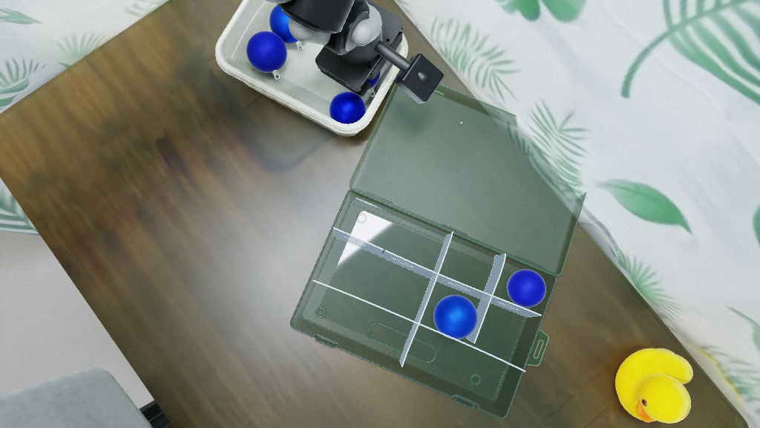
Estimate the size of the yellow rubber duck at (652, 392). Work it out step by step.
True size ≈ 9.1 cm
Opposite edges: (651, 421), (656, 348)
Size in the image = √((656 − 651)² + (421 − 348)²) = 73 px
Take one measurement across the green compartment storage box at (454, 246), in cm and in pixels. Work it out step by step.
True size ≈ 39.6 cm
Opposite edges: (400, 375), (512, 113)
Size in the image = √((512 − 400)² + (375 − 113)²) = 285 px
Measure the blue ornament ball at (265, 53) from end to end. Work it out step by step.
True size ≈ 5.4 cm
Opposite edges: (260, 71), (273, 32)
Size in the image = √((273 − 260)² + (71 − 32)²) = 41 px
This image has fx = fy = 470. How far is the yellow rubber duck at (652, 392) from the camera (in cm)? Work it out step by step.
Distance from the camera = focal length × true size ÷ size in the image = 470 × 9.1 ÷ 73 = 58.6 cm
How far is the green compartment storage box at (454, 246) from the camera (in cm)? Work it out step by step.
Distance from the camera = focal length × true size ÷ size in the image = 470 × 39.6 ÷ 285 = 65.3 cm
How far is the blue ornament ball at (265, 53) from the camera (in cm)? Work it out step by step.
Distance from the camera = focal length × true size ÷ size in the image = 470 × 5.4 ÷ 41 = 61.9 cm
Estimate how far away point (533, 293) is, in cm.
60.5
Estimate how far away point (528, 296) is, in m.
0.606
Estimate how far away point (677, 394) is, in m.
0.562
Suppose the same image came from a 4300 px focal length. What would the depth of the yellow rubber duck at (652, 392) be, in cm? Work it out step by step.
Distance from the camera = focal length × true size ÷ size in the image = 4300 × 9.1 ÷ 73 = 536.0 cm
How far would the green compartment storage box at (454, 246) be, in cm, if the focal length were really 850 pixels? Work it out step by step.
Distance from the camera = focal length × true size ÷ size in the image = 850 × 39.6 ÷ 285 = 118.1 cm
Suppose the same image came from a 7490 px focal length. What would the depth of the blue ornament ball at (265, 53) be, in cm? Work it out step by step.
Distance from the camera = focal length × true size ÷ size in the image = 7490 × 5.4 ÷ 41 = 986.5 cm
